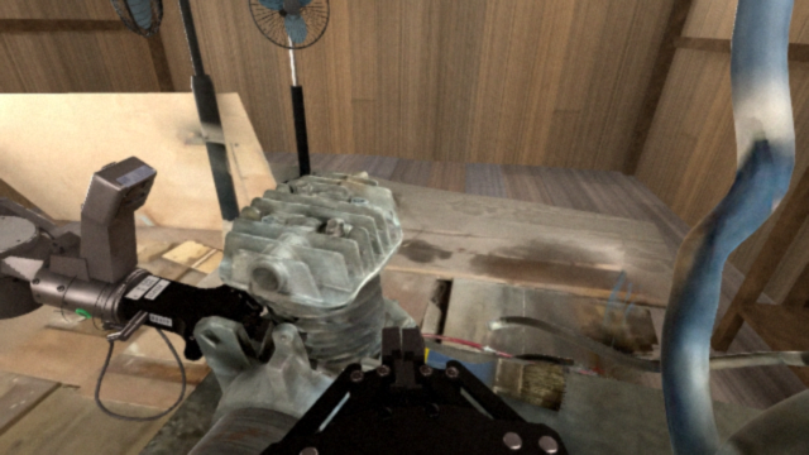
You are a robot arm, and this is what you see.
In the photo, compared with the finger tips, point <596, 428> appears lower.
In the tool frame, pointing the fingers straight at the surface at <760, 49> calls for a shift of 0.174 meters to the right and 0.122 meters up.
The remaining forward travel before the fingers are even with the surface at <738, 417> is 0.119 meters.
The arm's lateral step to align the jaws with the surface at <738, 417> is 0.366 meters to the right.
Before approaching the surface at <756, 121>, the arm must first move 0.177 meters to the right and 0.090 meters up.
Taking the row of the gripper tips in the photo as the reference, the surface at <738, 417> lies below it.
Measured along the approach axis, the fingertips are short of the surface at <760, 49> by 0.043 meters.
